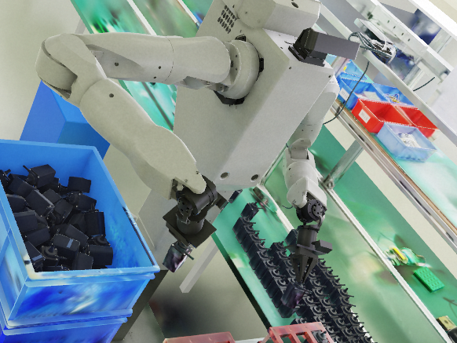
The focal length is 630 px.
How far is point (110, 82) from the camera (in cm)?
132.0
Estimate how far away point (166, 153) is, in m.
1.24
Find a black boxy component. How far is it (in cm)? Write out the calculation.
Position in the image: (45, 177)
Opposite edges: (27, 176), (54, 175)
Size in pixels = √((54 − 27)² + (176 − 175)²) = 27 px
Physical size ≈ 7.6 cm
Depth = focal length × physical size ÷ size in pixels = 630 × 7.6 ÷ 27 = 177.3 cm
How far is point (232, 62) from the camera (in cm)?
166.9
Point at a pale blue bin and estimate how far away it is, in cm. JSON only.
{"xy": [414, 147], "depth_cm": 223.3}
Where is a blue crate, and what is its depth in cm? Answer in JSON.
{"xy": [12, 282], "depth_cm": 144.0}
